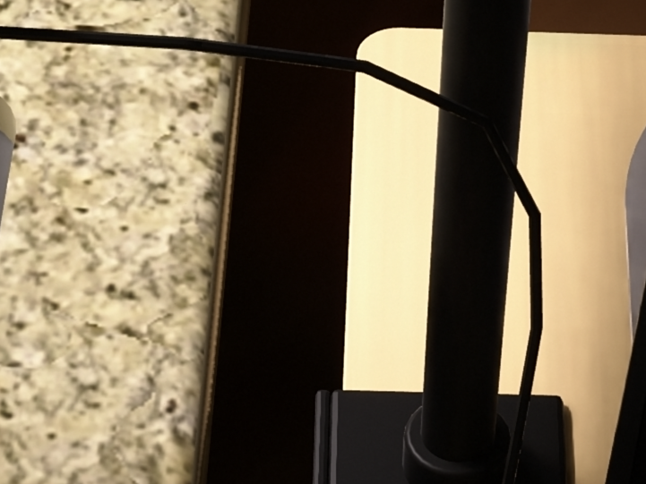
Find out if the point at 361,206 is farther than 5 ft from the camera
No
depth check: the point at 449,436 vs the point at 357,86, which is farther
point at 357,86
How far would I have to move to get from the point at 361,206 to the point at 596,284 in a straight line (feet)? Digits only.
0.4
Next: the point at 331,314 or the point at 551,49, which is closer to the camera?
point at 551,49
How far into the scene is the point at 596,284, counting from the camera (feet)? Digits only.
4.1
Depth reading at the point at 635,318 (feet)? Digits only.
4.0
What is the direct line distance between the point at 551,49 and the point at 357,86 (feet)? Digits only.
0.3
